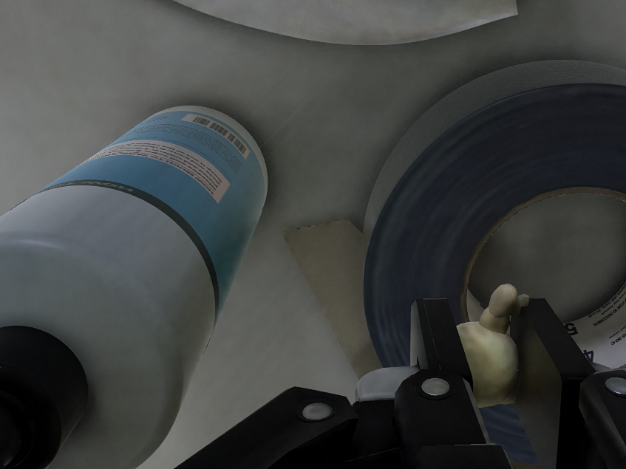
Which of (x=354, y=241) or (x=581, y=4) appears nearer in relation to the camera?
(x=581, y=4)

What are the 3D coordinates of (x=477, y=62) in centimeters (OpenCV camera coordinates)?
(6.6, -6.9, 31.8)

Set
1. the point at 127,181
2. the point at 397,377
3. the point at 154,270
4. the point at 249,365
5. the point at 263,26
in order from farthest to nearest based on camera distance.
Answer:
the point at 249,365 > the point at 263,26 > the point at 127,181 > the point at 154,270 > the point at 397,377

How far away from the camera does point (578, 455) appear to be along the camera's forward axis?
133 millimetres

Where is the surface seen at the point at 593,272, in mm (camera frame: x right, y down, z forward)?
(122, 16, 343)

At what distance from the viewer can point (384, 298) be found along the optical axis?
295 millimetres

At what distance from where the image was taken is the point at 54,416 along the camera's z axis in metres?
0.152

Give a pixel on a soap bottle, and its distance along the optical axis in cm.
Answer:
(184, 236), 20.3 cm

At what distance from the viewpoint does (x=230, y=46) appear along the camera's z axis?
1.055 ft

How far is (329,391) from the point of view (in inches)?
14.48

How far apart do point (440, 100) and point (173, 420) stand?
0.193 metres

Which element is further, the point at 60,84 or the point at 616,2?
the point at 60,84

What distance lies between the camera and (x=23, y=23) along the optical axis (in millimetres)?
323

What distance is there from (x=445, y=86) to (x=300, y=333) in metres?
0.126

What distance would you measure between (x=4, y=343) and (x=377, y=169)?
0.203 m

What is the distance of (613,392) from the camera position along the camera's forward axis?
4.70 inches

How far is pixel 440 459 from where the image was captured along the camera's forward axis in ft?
0.316

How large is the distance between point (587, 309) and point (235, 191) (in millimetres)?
176
